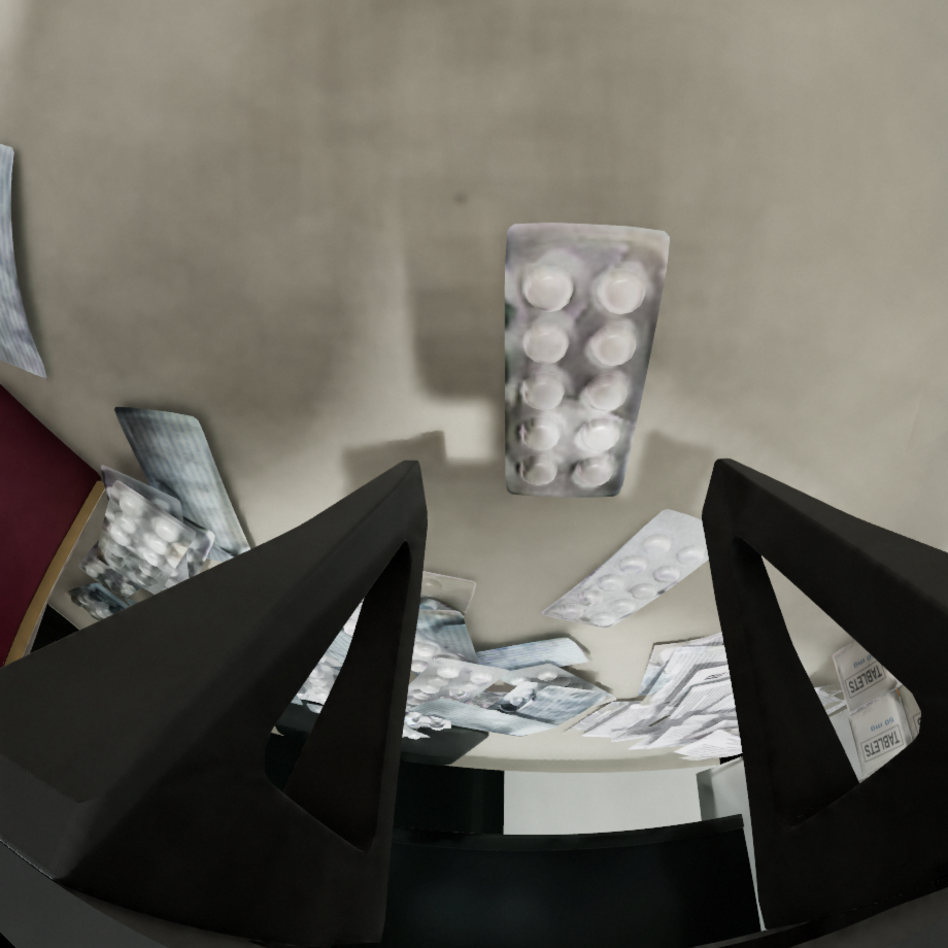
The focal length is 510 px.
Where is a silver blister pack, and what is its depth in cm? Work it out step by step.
Position in the image: (580, 441)
Endpoints: (505, 357), (648, 363)
Span in pixels = √((648 − 505)² + (363 − 357)²) = 143 px
Actual span ≈ 3.4 cm
Depth = focal length × actual span ÷ span in pixels = 510 × 3.4 ÷ 143 = 12.1 cm
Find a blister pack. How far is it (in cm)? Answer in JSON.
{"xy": [143, 535], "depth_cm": 14.5}
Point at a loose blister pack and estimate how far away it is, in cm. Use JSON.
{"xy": [659, 556], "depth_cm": 16.9}
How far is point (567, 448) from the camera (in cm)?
13.3
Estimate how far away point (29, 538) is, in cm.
10.8
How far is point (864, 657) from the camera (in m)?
0.234
